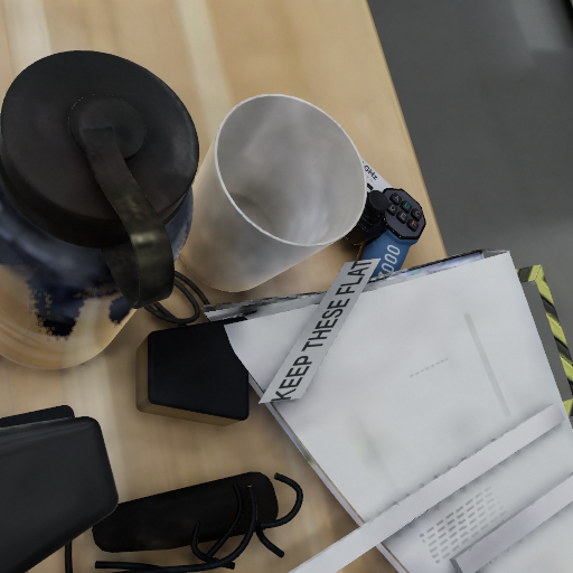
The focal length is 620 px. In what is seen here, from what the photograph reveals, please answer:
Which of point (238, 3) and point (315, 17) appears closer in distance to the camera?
point (238, 3)

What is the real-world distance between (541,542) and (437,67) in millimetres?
2046

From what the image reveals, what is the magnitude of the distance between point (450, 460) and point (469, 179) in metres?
1.82

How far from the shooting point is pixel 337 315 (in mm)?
419

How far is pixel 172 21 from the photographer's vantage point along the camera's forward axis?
0.50 m

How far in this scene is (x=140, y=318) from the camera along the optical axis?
415mm

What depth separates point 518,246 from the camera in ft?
6.90

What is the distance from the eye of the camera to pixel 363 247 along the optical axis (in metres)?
0.49

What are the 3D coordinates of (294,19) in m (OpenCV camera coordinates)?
(0.008, -0.242, 0.562)

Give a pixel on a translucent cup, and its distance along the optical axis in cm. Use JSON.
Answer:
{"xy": [285, 196], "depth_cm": 44.8}

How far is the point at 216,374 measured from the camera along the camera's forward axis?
38.4cm

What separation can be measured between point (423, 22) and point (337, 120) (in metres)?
1.92

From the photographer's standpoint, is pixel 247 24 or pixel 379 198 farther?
pixel 247 24

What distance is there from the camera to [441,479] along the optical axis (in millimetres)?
396

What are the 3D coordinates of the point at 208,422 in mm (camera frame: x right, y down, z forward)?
(-51, 88, 403)

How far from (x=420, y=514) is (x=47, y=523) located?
0.24 metres

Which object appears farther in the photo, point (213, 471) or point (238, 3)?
point (238, 3)

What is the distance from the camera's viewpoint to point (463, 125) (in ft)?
7.10
